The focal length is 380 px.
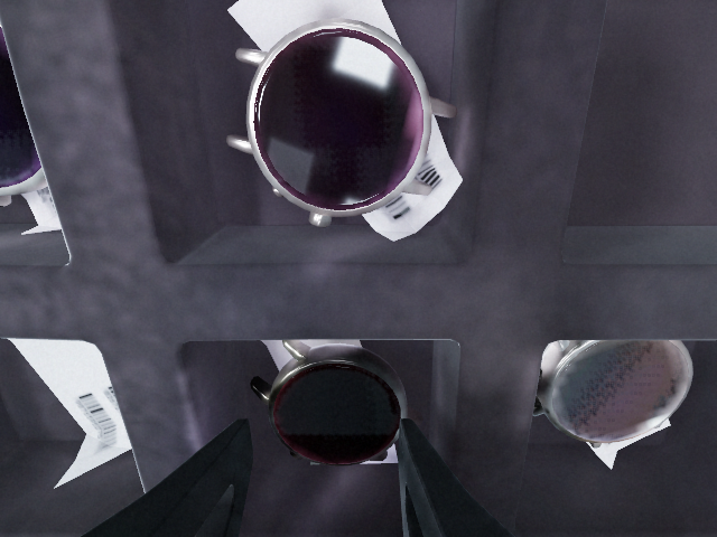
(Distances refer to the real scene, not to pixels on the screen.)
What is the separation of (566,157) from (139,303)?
3.33 inches

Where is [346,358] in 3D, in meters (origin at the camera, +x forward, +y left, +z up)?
(0.100, 0.003, -0.024)

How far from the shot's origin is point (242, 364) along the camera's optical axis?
11.6cm

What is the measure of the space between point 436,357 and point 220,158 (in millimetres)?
80

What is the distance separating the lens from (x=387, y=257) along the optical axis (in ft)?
0.252

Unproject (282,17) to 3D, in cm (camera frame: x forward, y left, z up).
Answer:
(8.0, 1.6, 5.3)

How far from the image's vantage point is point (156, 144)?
0.072 metres

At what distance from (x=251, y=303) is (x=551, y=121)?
0.209ft

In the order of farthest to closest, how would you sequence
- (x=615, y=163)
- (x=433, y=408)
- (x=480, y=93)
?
1. (x=433, y=408)
2. (x=615, y=163)
3. (x=480, y=93)

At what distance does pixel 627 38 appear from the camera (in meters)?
0.085

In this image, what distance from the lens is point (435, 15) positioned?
3.31 inches

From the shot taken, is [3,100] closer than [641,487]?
Yes

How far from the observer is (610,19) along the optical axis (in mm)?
84

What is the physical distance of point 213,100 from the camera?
0.296 ft

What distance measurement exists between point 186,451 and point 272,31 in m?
0.096

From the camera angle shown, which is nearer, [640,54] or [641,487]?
[640,54]

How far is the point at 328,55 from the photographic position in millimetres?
75
